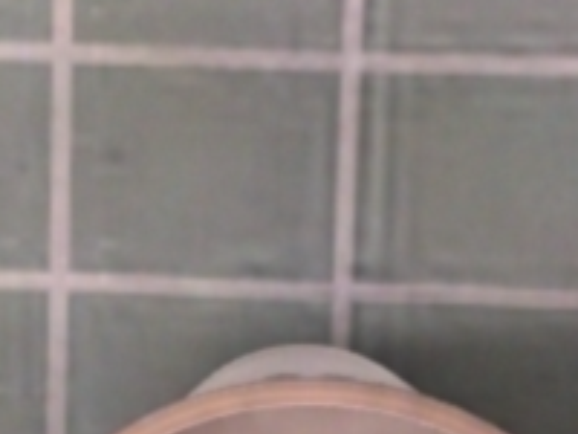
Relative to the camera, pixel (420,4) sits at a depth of 22.7cm.
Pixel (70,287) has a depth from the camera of 23.0cm.
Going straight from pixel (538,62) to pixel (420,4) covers 2.2cm.
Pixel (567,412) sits 23.2cm from the camera.
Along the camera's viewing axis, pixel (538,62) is 22.7cm out.
